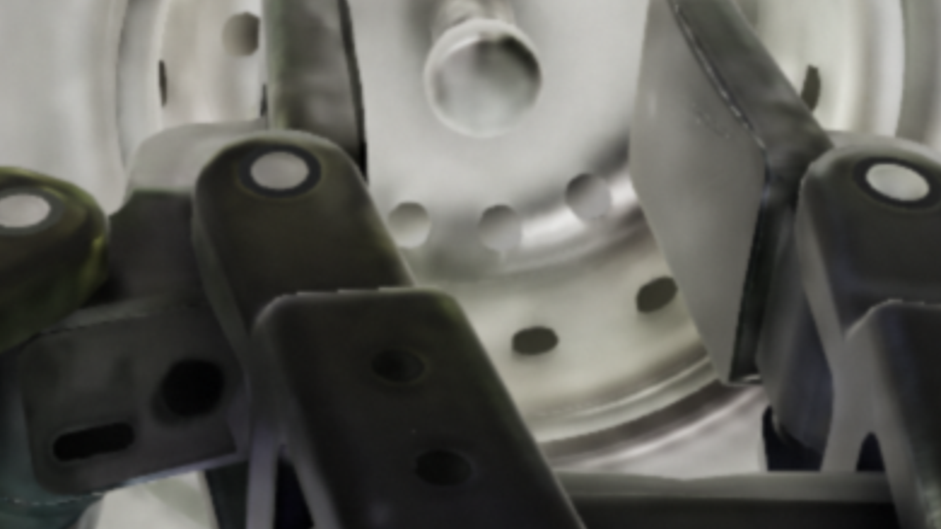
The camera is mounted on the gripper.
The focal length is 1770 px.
The planar move that aligns the end effector with the surface at [601, 298] is two centimetres to the right and four centimetres down.
The remaining forward travel before the fingers are even with the surface at [601, 298] is two centimetres.
